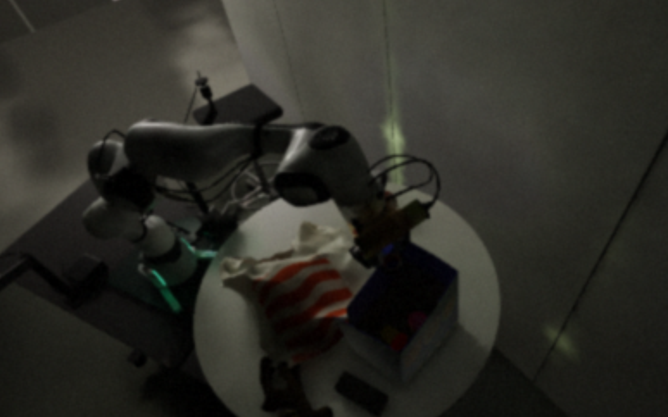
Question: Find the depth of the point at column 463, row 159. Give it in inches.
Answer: 60.3 in

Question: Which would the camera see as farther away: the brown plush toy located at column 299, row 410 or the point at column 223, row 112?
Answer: The point at column 223, row 112

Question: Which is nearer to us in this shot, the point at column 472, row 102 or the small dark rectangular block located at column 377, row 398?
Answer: The small dark rectangular block located at column 377, row 398

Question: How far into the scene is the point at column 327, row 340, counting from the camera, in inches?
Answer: 41.6 in

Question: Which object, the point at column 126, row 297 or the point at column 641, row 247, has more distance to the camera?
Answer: The point at column 126, row 297

